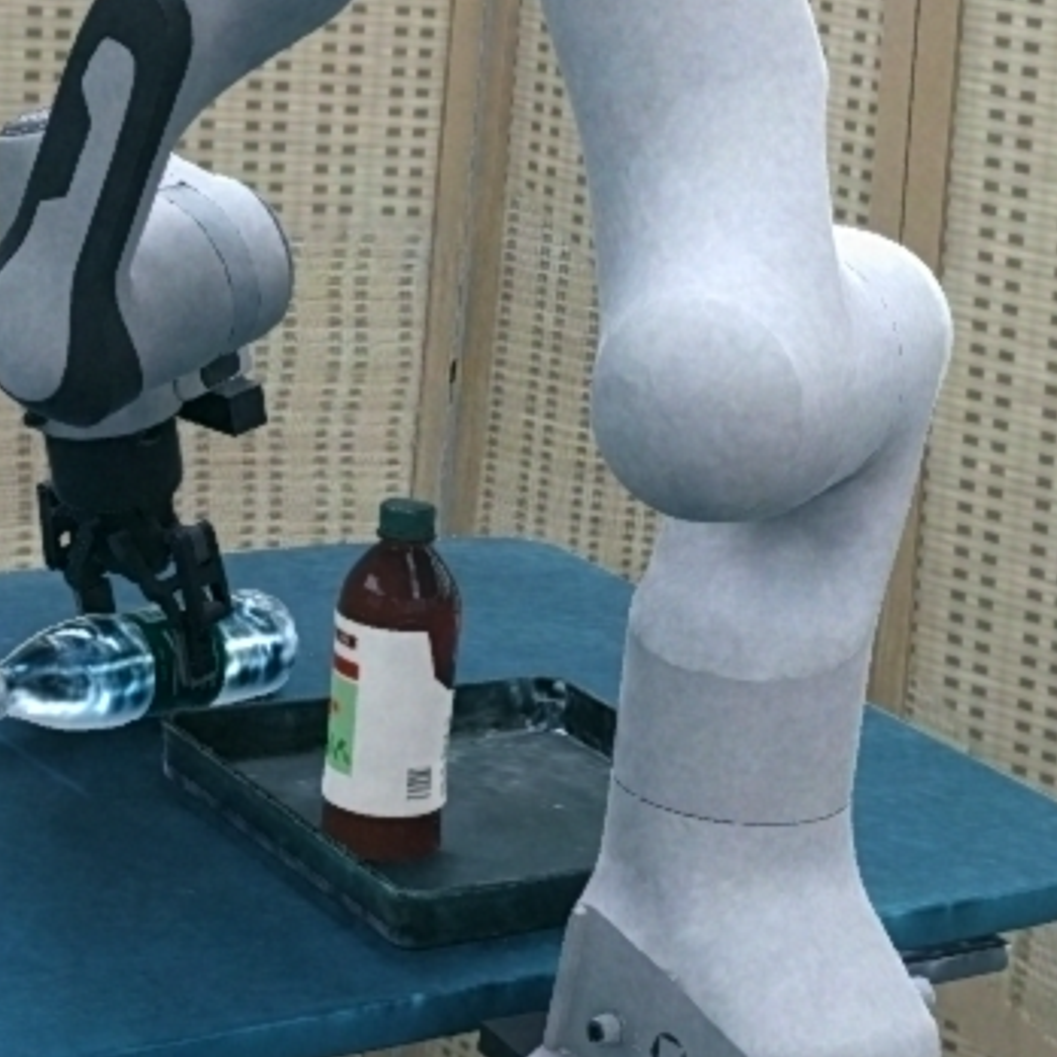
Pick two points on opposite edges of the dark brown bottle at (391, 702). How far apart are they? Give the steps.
True size ≈ 17.4 cm
Edges: (380, 862), (403, 540)
Size in pixels = √((403 − 380)² + (862 − 540)²) = 323 px
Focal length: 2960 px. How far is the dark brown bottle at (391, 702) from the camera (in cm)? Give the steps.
Distance from the camera = focal length × true size ÷ size in pixels = 2960 × 17.4 ÷ 323 = 159.5 cm
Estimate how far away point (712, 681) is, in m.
1.284
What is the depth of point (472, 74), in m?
2.432
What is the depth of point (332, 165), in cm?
240.7
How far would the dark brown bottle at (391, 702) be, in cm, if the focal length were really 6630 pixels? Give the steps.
Distance from the camera = focal length × true size ÷ size in pixels = 6630 × 17.4 ÷ 323 = 357.2 cm
